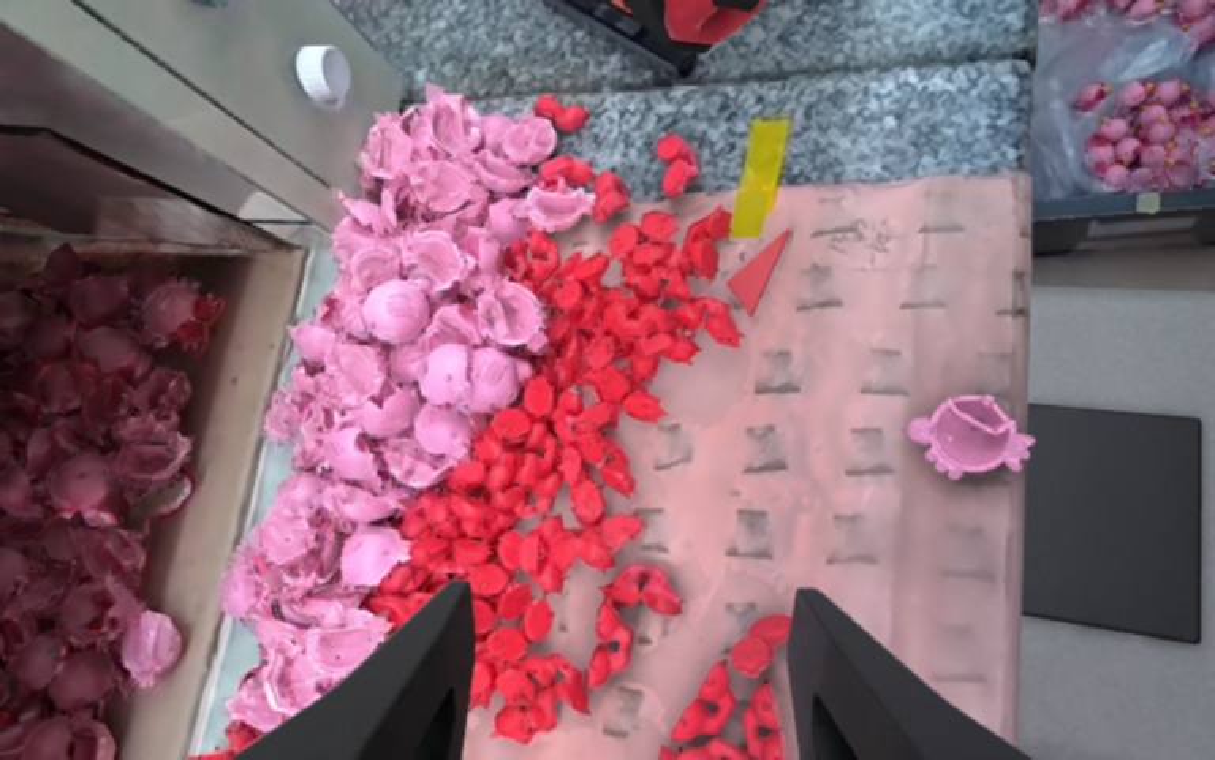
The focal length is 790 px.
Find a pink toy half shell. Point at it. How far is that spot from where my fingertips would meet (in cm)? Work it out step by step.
Where the fingertips would meet: pixel (631, 615), depth ≈ 11.7 cm
Pink toy half shell: pixel (973, 426), depth ≈ 29.5 cm
Forward = object depth - fingertip depth = 29.5 - 11.7 = 17.8 cm
Right of the fingertips ≈ 13.3 cm
Down from the fingertips ≈ -1.8 cm
Total distance = √(forward² + right² + down²) = √(17.8² + 13.3² + (-1.8)²) = 22.3 cm
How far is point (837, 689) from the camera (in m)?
0.093
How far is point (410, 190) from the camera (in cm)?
39.0
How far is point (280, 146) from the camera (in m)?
0.365
